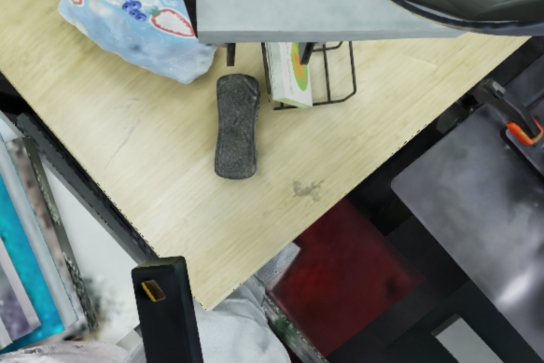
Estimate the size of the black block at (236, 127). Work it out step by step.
Real size ≈ 12.7 cm
Edges: (236, 180), (238, 73)
Size in the image = √((238 - 236)² + (180 - 73)²) = 107 px
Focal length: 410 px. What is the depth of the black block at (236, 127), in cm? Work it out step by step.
Depth = focal length · real size / size in the image = 410 · 12.7 / 107 = 48.7 cm
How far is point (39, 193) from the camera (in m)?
0.564
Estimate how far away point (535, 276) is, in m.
0.547
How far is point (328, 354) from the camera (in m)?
1.265
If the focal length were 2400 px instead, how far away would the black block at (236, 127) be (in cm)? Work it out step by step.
Depth = focal length · real size / size in the image = 2400 · 12.7 / 107 = 284.9 cm
